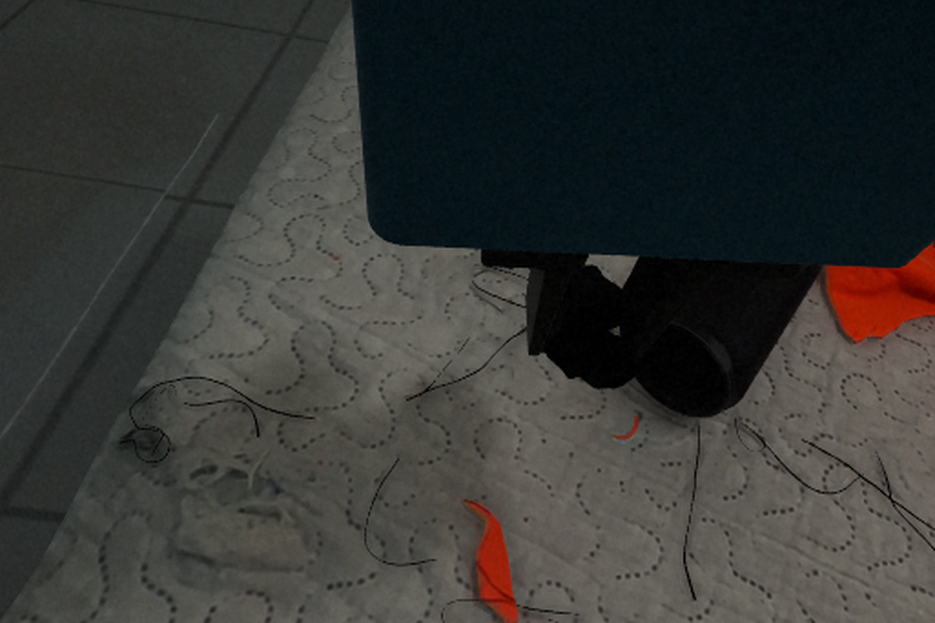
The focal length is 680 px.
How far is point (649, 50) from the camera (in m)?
0.11
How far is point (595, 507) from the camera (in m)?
0.27
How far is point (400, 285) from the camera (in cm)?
33.2
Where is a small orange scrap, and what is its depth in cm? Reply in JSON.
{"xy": [498, 583], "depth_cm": 24.4}
